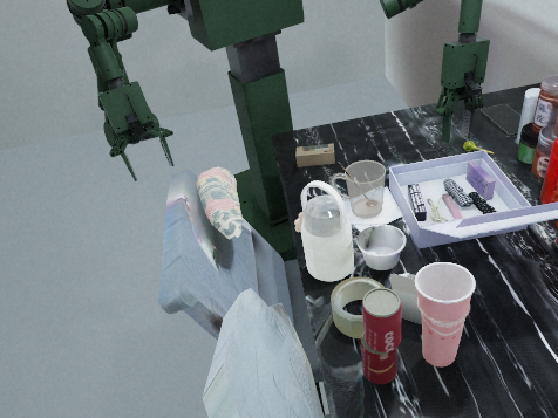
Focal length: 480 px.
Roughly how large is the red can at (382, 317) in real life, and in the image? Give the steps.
Actual size ≈ 9.6 cm
Edge pixels: (382, 288), (382, 352)
Size in the image = 352 - 288 = 64 px
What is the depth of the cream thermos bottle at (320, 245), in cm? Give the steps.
Actual size ≈ 9.4 cm
Edge pixels: (303, 247), (352, 243)
Size in the image = √((352 - 303)² + (247 - 243)²) = 49 px
Distance = focal length × actual size / size in the image = 480 × 9.4 / 49 = 92.1 cm
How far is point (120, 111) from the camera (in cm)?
110.3
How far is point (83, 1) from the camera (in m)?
1.139
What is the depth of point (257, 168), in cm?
167.2
